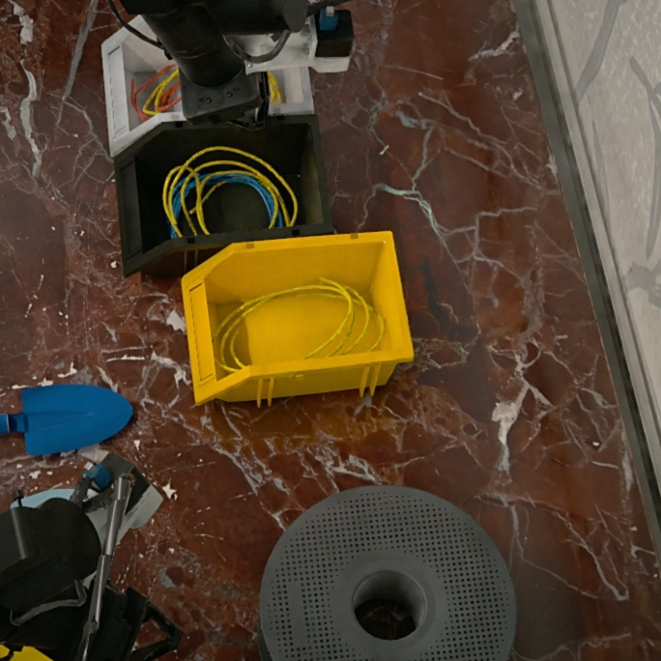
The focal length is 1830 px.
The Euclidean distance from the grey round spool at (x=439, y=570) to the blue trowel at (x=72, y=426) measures 0.33 m.
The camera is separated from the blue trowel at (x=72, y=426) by 1.52 m.
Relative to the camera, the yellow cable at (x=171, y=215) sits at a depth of 1.57 m.
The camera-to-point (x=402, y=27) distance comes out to 1.74 m.
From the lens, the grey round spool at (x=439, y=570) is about 1.42 m away.
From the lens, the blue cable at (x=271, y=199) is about 1.62 m away.
